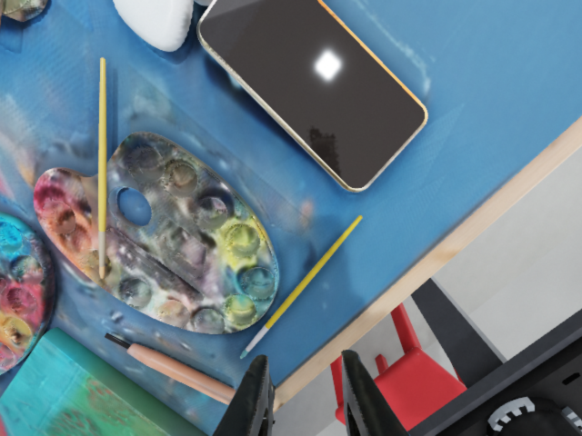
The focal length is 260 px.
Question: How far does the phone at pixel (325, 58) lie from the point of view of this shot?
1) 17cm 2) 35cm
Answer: 1) 17cm

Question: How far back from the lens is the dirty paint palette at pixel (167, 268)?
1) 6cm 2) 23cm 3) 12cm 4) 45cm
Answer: 2) 23cm

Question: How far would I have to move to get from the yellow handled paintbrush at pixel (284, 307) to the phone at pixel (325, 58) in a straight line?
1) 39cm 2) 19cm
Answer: 2) 19cm

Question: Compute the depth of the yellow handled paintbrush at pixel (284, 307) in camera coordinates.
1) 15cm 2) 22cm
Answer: 2) 22cm

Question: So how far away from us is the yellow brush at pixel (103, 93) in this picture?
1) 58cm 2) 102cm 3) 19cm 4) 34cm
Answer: 3) 19cm

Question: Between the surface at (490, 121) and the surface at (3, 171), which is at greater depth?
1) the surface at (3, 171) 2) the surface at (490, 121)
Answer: 1) the surface at (3, 171)

